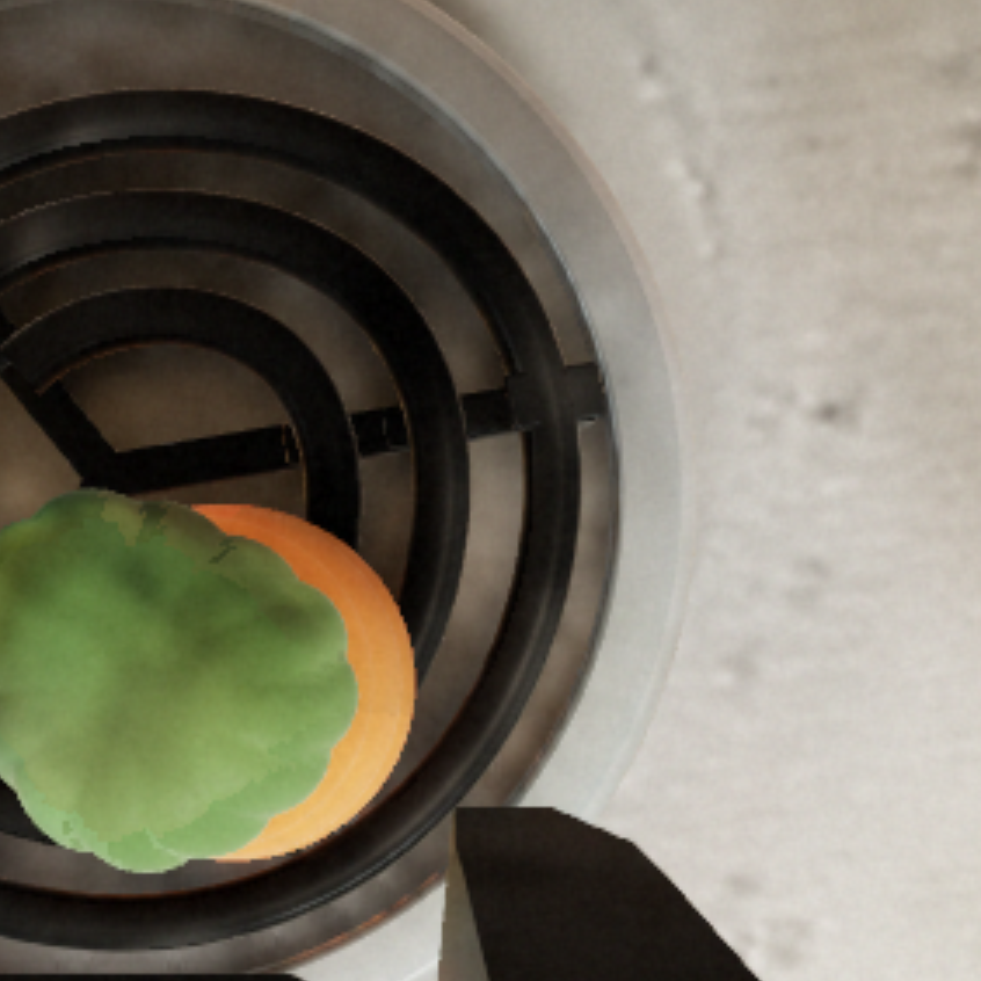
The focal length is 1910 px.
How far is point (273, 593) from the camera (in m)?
0.168
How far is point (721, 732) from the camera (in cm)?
22.9
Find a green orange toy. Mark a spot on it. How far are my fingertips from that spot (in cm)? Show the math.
Where the fingertips would meet: pixel (108, 906), depth ≈ 14.8 cm
Green orange toy: pixel (196, 704), depth ≈ 16.4 cm
Ahead = object depth - fingertip depth = 16.4 - 14.8 = 1.6 cm
Right of the fingertips ≈ 0.6 cm
Down from the fingertips ≈ -1.6 cm
Total distance = √(ahead² + right² + down²) = √(1.6² + 0.6² + (-1.6)²) = 2.3 cm
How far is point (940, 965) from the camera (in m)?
0.231
